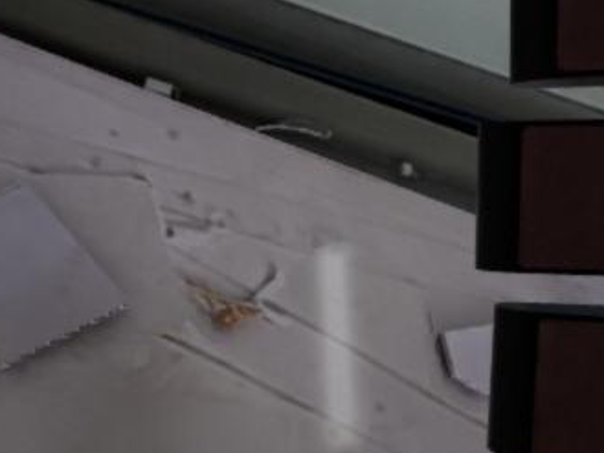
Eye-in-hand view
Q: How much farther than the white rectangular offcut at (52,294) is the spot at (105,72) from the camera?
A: approximately 62 millimeters
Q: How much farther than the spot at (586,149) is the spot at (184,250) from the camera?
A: approximately 144 millimeters
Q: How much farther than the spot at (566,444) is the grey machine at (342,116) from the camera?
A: approximately 198 millimeters
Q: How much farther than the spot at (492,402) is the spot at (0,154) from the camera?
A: approximately 122 millimeters
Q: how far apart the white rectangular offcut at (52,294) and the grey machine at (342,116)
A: approximately 143 millimeters
